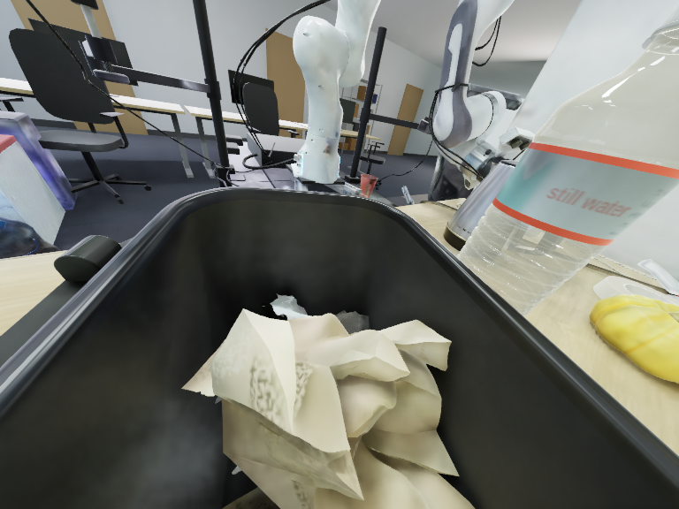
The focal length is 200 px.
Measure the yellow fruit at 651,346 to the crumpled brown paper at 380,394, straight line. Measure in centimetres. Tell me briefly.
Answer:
Approximately 43.7 cm.
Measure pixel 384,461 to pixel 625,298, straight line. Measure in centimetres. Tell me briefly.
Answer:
Approximately 46.1 cm.
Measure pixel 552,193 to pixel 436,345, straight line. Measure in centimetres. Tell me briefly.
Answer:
Approximately 10.6 cm.
